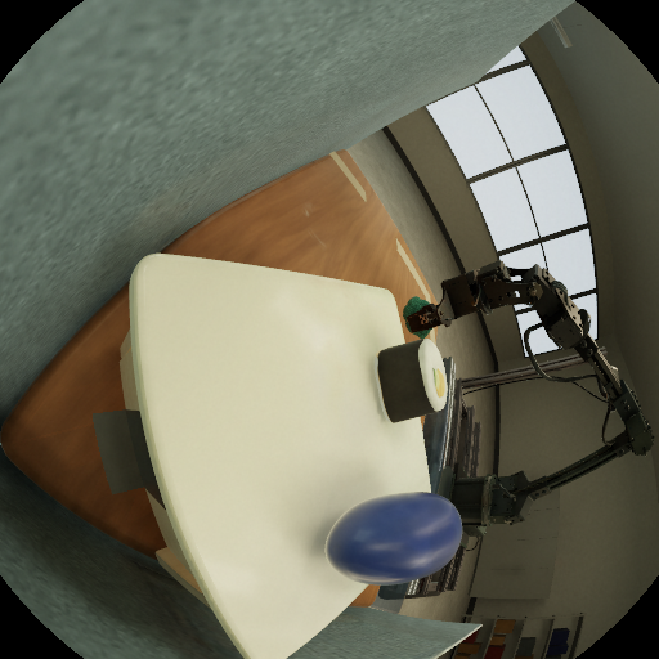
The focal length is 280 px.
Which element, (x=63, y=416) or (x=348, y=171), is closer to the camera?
(x=63, y=416)

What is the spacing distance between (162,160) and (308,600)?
15.8 cm

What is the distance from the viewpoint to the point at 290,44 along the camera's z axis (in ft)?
0.14

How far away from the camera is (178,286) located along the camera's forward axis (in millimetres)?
72

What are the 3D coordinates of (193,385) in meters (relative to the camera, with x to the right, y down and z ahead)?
(-0.037, 0.015, 0.069)

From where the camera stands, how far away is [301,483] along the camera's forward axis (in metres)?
0.09

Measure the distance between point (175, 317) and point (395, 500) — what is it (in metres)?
0.09

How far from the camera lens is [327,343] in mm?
117

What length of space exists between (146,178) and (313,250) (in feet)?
0.80

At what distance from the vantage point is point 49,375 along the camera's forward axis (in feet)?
0.32

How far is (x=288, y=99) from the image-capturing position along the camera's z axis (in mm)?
82

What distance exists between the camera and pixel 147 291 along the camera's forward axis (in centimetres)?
6.4

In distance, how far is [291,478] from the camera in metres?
0.09

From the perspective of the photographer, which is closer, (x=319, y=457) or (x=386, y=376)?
(x=319, y=457)

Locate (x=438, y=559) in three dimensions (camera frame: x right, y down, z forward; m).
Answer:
(0.037, 0.079, 0.069)

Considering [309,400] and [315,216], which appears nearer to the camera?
[309,400]

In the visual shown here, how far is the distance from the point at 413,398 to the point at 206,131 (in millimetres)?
131
